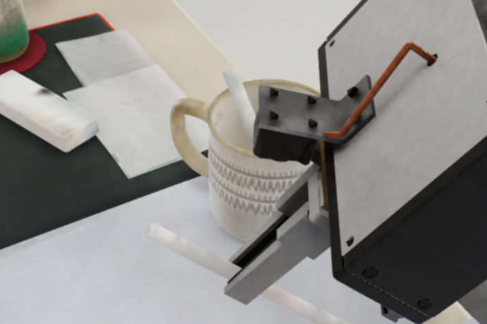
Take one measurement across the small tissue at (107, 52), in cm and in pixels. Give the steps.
True size: about 6.8 cm
Edges: (69, 65), (138, 43)
Apparent size = sqrt((138 - 69)^2 + (65 - 43)^2) = 72 px
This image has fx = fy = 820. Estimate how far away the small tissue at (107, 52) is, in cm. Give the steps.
Distance = focal length * true size / apparent size = 820 * 6.8 / 72 = 77.4 cm
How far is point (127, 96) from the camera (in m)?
0.690
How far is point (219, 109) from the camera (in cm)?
55.5
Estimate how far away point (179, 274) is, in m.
0.545
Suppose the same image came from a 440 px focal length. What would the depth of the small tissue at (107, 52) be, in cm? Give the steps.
Distance = focal length * true size / apparent size = 440 * 6.8 / 72 = 41.6 cm
